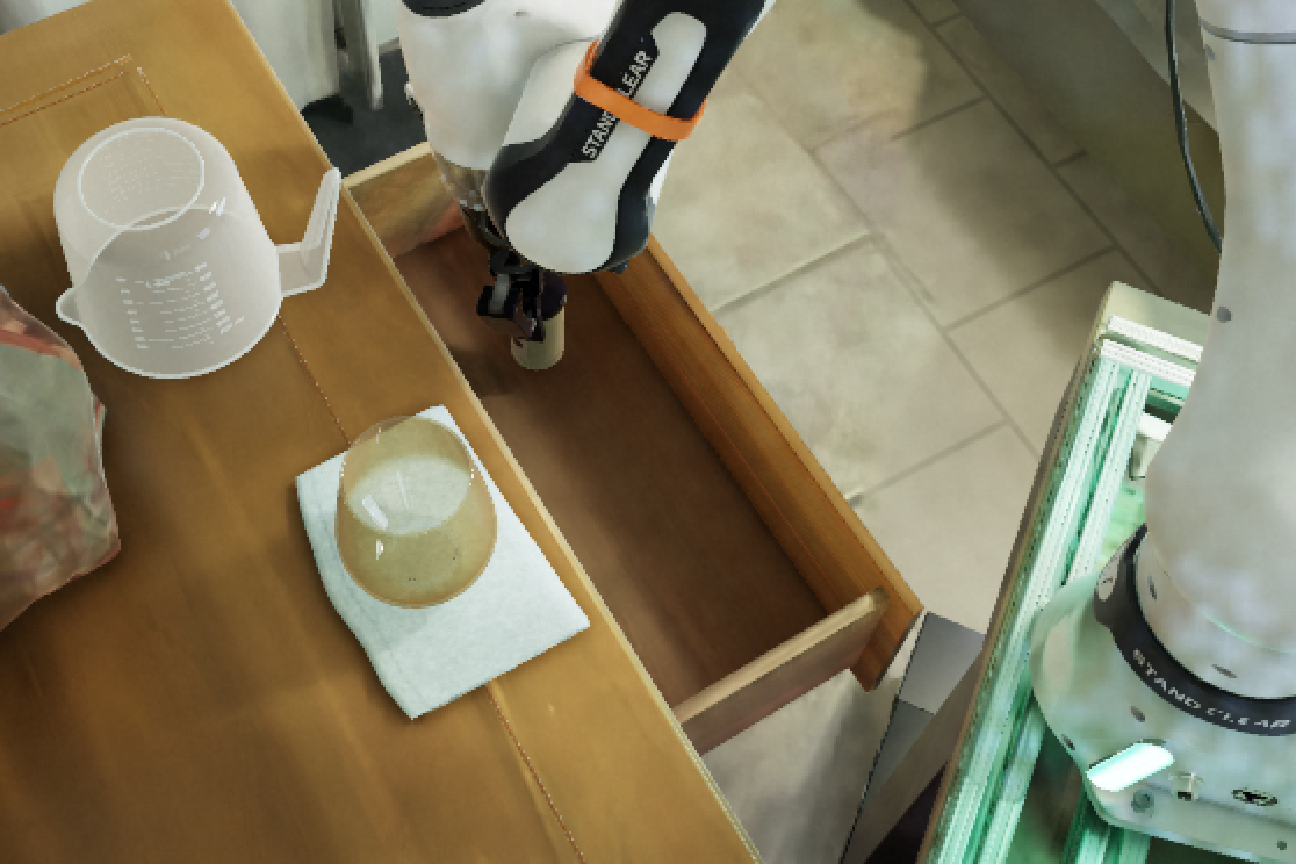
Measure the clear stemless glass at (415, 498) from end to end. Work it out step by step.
Physical size ≈ 10.5 cm
Edge pixels: (415, 416), (415, 607)
Size in the image = 607 - 416 = 191 px
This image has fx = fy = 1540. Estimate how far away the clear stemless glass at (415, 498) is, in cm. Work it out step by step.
Depth = focal length * physical size / size in the image = 1540 * 10.5 / 191 = 84.7 cm
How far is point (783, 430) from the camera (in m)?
1.07
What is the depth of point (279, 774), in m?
0.84
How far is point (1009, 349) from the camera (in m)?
2.00
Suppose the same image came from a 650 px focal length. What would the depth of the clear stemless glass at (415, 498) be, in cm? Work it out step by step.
Depth = focal length * physical size / size in the image = 650 * 10.5 / 191 = 35.7 cm
